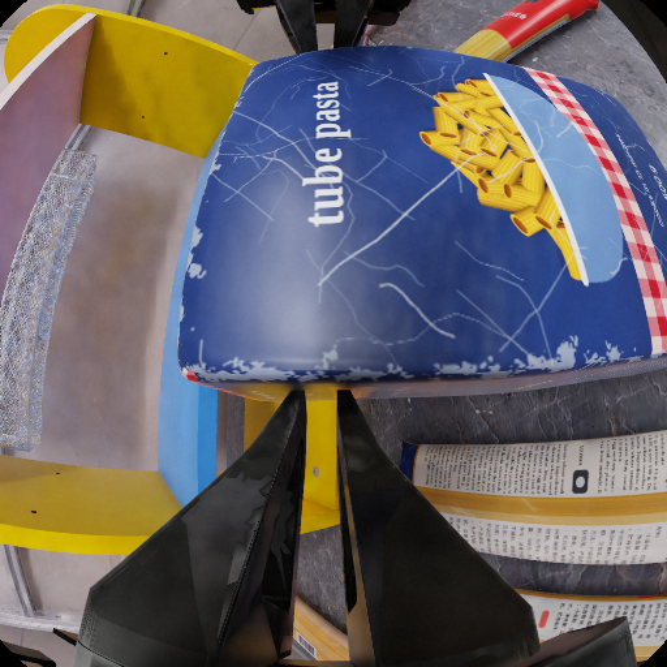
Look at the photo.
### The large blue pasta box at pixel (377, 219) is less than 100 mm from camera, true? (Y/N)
Y.

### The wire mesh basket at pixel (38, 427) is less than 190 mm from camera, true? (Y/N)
N.

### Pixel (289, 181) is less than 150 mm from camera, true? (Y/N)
Y.

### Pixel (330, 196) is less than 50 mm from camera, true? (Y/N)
N.

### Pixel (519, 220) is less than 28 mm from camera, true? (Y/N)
N.

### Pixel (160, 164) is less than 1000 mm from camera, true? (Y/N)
Y.

